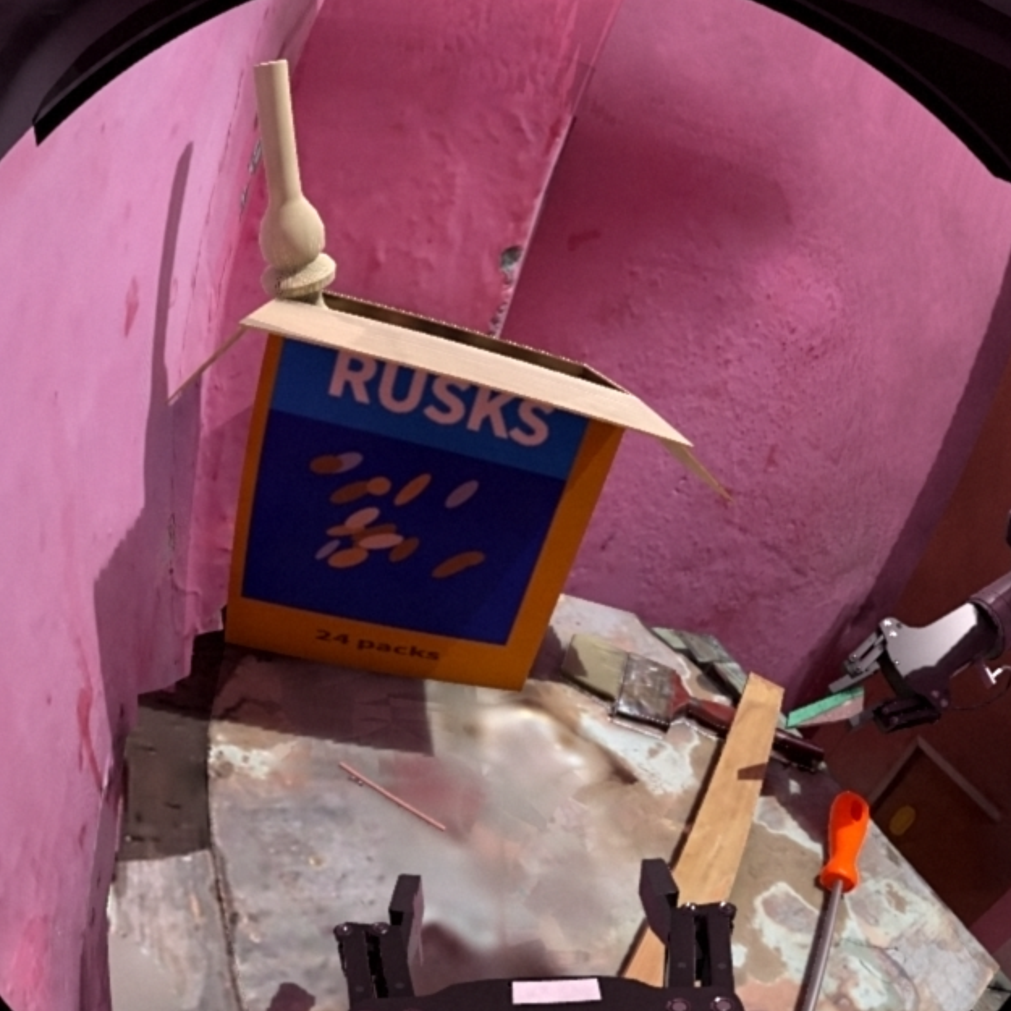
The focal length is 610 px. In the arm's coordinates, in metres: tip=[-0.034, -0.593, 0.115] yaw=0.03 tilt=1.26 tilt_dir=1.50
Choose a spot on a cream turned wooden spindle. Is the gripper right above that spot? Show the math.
Cream turned wooden spindle: pixel (293, 280)
Where the gripper would land: (456, 1001)
Gap right in the image ≈ -0.166 m
Gap up in the image ≈ 0.200 m
Image right, in the arm's axes = (cos(yaw), sin(yaw)) = (cos(0.03), sin(0.03)) = (1.000, 0.030)
Image up, in the arm's axes = (-sin(yaw), cos(yaw)) = (-0.030, 1.000)
Move = gap right × image right + gap up × image up = -0.166 × (1.000, 0.030) + 0.200 × (-0.030, 1.000) = (-0.172, 0.195) m
Target = tip + move = (-0.034, -0.593) + (-0.172, 0.195) = (-0.206, -0.398) m
Distance to move = √((-0.172)² + 0.195²) = 0.260 m
Lined up (within 0.02 m)? 0.260 ≥ 0.02, so no
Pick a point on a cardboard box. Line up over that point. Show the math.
Cardboard box: pixel (372, 508)
Where the gripper would land: (456, 1001)
Gap right in the image ≈ -0.094 m
Gap up in the image ≈ 0.224 m
Image right, in the arm's axes = (cos(yaw), sin(yaw)) = (cos(0.03), sin(0.03)) = (1.000, 0.030)
Image up, in the arm's axes = (-sin(yaw), cos(yaw)) = (-0.030, 1.000)
Move = gap right × image right + gap up × image up = -0.094 × (1.000, 0.030) + 0.224 × (-0.030, 1.000) = (-0.101, 0.221) m
Target = tip + move = (-0.034, -0.593) + (-0.101, 0.221) = (-0.135, -0.372) m
Distance to move = √((-0.101)² + 0.221²) = 0.243 m
Lined up to begin with (within 0.02 m)? 0.243 ≥ 0.02, so no
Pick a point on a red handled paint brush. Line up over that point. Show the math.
Red handled paint brush: pixel (626, 676)
Where the gripper would land: (456, 1001)
Gap right in the image ≈ 0.126 m
Gap up in the image ≈ 0.279 m
Image right, in the arm's axes = (cos(yaw), sin(yaw)) = (cos(0.03), sin(0.03)) = (1.000, 0.030)
Image up, in the arm's axes = (-sin(yaw), cos(yaw)) = (-0.030, 1.000)
Move = gap right × image right + gap up × image up = 0.126 × (1.000, 0.030) + 0.279 × (-0.030, 1.000) = (0.118, 0.283) m
Target = tip + move = (-0.034, -0.593) + (0.118, 0.283) = (0.084, -0.310) m
Distance to move = √(0.118² + 0.283²) = 0.307 m
Lined up to begin with (within 0.02 m)? 0.307 ≥ 0.02, so no
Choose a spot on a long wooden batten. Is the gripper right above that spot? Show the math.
Long wooden batten: pixel (707, 862)
Where the gripper would land: (456, 1001)
Gap right in the image ≈ 0.144 m
Gap up in the image ≈ 0.092 m
Image right, in the arm's axes = (cos(yaw), sin(yaw)) = (cos(0.03), sin(0.03)) = (1.000, 0.030)
Image up, in the arm's axes = (-sin(yaw), cos(yaw)) = (-0.030, 1.000)
Move = gap right × image right + gap up × image up = 0.144 × (1.000, 0.030) + 0.092 × (-0.030, 1.000) = (0.141, 0.096) m
Target = tip + move = (-0.034, -0.593) + (0.141, 0.096) = (0.107, -0.497) m
Distance to move = √(0.141² + 0.096²) = 0.171 m
Lined up (within 0.02 m)? 0.171 ≥ 0.02, so no
